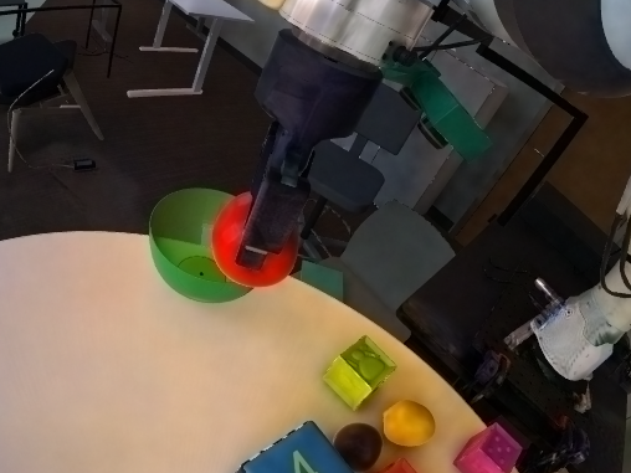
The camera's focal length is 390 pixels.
1. Which of the chair located at <19, 70> and the yellow lemon located at <404, 426> is the camera farther from? Answer in a sentence.
Of the chair located at <19, 70> and the yellow lemon located at <404, 426>, the one sitting further away is the chair.
2. Which is farther away in this picture, point <118, 234> or point <337, 270>? Answer in a sentence.
Looking at point <118, 234> and point <337, 270>, the one further back is point <337, 270>.
3. How far does point <337, 270> sit from the yellow lemon located at <404, 426> in centimetres? Answer in a sentence.
The 3D distance between the yellow lemon located at <404, 426> and point <337, 270> comes to 119 cm.
4. Which object, point <601, 251> or the yellow green block located at <363, 364>, has more distance to the camera? Answer in a sentence.
Given point <601, 251> and the yellow green block located at <363, 364>, the farther one from the lens is point <601, 251>.
5. Looking at this photo, is point <179, 441> farther from the camera than point <567, 323>? Yes or no?
No.
6. Find the distance between the chair located at <19, 70> and the yellow green block located at <363, 364>. I need it in centimetres. Answer in a sentence.
The Euclidean distance from the chair located at <19, 70> to the yellow green block located at <363, 364> measures 205 cm.
7. I need to know which of point <596, 389> and point <626, 272> is farther from the camera. Answer in a sentence.
Given point <596, 389> and point <626, 272>, the farther one from the lens is point <596, 389>.
